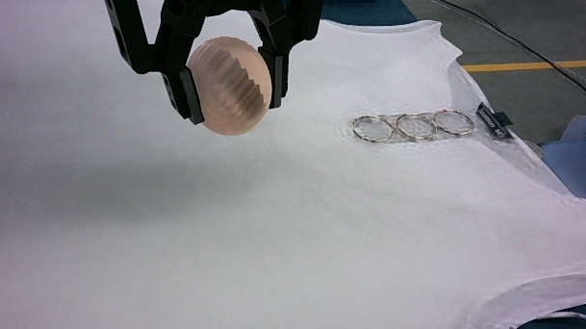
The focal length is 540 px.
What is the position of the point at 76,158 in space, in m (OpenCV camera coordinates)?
(-0.163, -0.005, 0.407)

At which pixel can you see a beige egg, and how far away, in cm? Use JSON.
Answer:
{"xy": [242, 84], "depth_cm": 31.9}

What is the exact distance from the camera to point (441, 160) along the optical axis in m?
0.44

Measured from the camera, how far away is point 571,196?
41.3cm

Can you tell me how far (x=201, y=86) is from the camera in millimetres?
323

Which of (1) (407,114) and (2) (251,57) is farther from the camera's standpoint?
(1) (407,114)

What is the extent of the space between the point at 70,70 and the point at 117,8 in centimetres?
24.5

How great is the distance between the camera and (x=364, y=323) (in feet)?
1.05

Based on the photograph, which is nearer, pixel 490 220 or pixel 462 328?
pixel 462 328

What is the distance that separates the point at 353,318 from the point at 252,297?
6.2 cm

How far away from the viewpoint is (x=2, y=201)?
0.37 meters

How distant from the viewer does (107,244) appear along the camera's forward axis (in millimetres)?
349

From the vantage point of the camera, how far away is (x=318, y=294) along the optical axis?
33.2cm

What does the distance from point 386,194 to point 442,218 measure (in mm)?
44

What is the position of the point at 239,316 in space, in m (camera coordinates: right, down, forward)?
(-0.032, 0.089, 0.316)

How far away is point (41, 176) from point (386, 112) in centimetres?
28.7

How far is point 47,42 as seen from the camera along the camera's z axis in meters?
0.53

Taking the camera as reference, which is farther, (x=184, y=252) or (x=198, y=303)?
(x=184, y=252)
